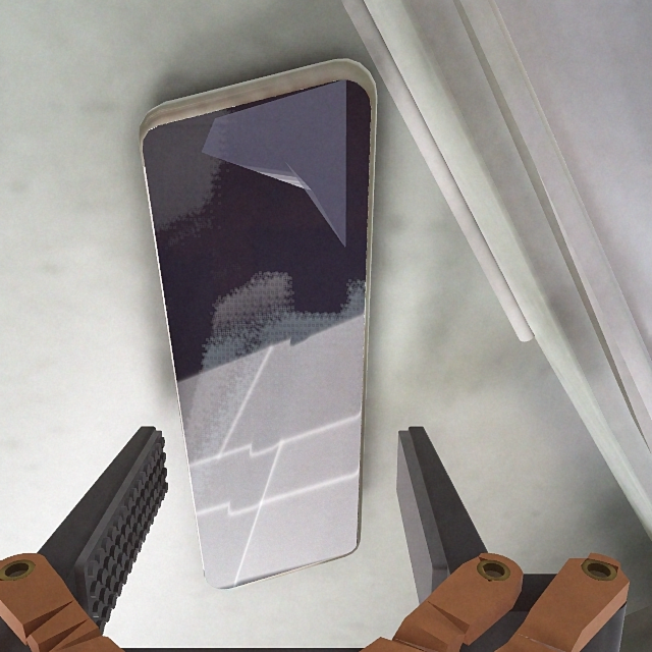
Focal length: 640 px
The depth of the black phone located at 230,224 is 15.8 centimetres.
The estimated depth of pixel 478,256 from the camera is 18.1 centimetres.
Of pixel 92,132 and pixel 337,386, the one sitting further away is pixel 337,386.
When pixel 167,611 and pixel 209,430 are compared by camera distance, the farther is pixel 167,611.
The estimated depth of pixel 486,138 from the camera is 11.2 centimetres.
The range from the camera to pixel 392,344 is 19.6 centimetres.
